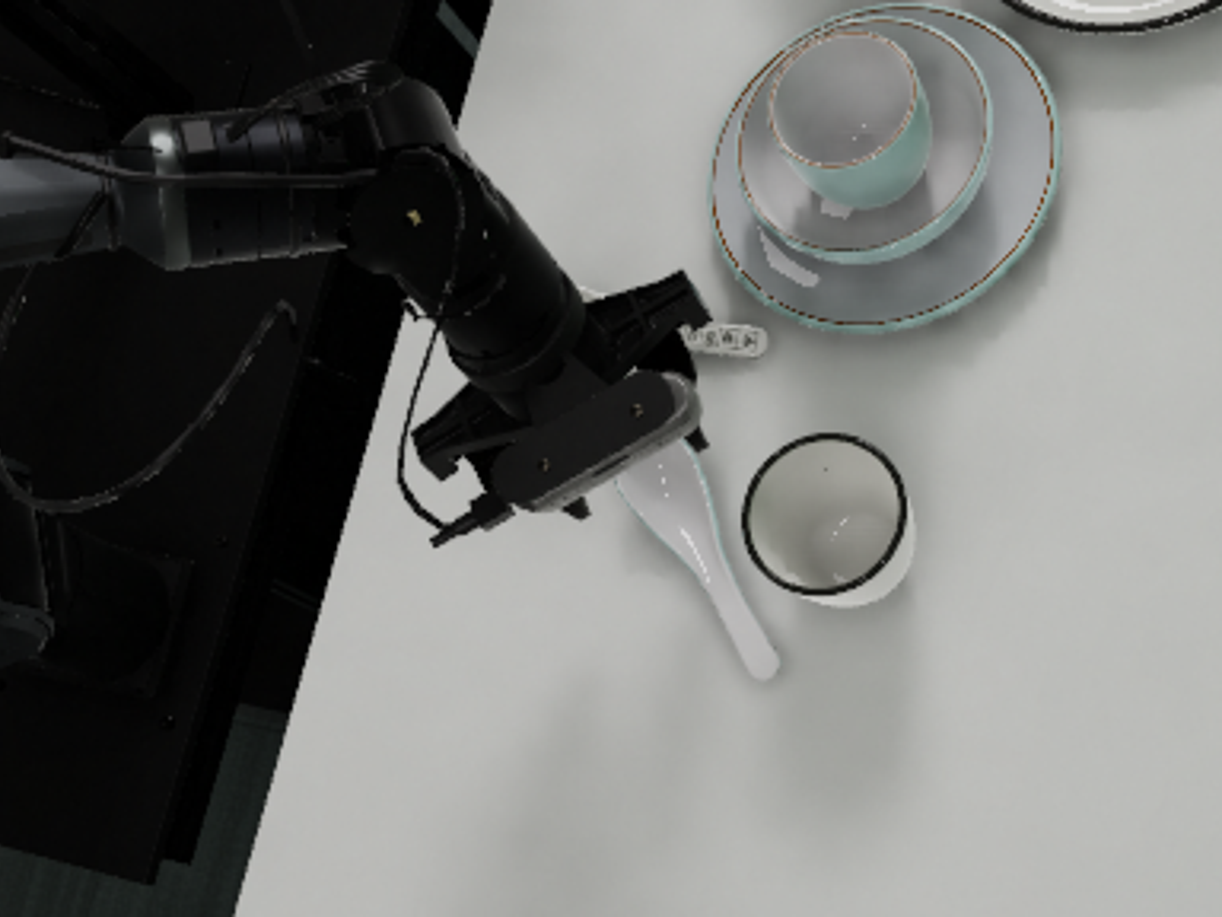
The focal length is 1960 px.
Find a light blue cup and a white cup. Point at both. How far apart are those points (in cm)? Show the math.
Light blue cup: at (879, 103), depth: about 98.7 cm
White cup: at (860, 526), depth: about 94.6 cm
Difference in the image plane: about 21.2 cm
Depth difference = 98.7 - 94.6 = 4.1 cm
Straight-line distance = sqrt(difference in the image plane^2 + depth difference^2) = sqrt(21.2^2 + 4.1^2) = 21.6 cm
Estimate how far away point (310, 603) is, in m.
1.322
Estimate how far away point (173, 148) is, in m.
0.724
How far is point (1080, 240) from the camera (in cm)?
95.9
